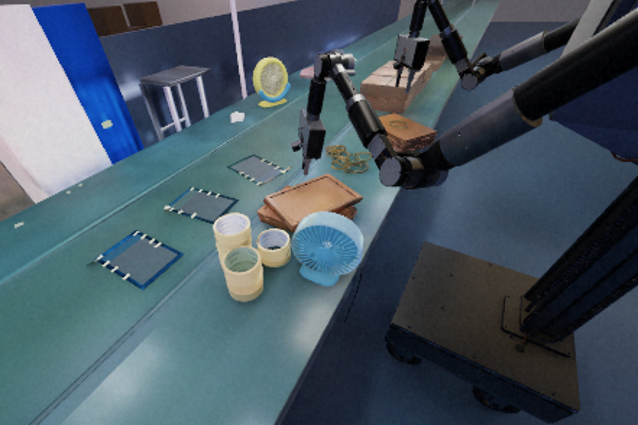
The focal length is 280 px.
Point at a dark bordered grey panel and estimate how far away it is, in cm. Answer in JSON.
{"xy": [190, 198], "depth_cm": 98.7}
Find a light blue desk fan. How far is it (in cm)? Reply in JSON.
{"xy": [316, 249], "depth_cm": 63.5}
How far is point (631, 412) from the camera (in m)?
1.085
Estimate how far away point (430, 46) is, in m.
2.042
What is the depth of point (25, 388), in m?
0.545
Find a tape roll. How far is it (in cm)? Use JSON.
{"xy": [252, 255], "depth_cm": 64.0}
